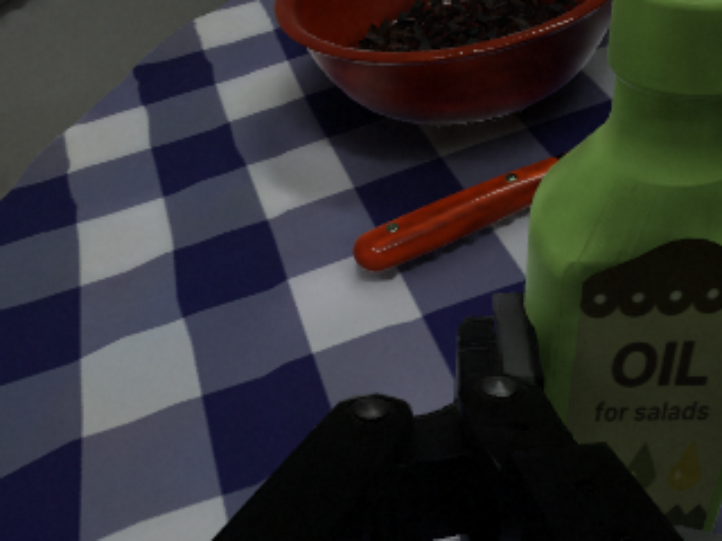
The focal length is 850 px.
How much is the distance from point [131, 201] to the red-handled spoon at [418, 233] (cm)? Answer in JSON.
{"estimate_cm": 15.2}

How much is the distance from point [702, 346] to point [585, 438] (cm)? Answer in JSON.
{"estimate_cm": 2.9}

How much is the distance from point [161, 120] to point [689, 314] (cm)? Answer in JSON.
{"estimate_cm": 36.3}

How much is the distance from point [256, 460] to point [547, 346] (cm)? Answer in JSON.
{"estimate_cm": 15.4}

